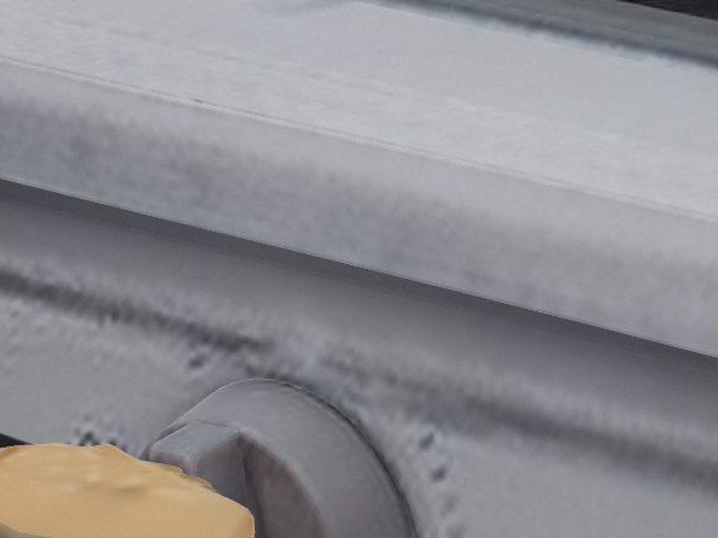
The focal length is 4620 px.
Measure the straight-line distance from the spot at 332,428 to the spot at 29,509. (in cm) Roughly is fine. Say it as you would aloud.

fifteen centimetres

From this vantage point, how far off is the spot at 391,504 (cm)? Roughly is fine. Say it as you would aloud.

sixty centimetres

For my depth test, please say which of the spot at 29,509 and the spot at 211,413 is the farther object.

the spot at 211,413

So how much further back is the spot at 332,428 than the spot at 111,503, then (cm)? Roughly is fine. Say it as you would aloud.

fifteen centimetres

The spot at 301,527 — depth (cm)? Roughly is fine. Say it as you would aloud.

sixty centimetres

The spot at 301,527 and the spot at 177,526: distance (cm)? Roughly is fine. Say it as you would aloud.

fifteen centimetres

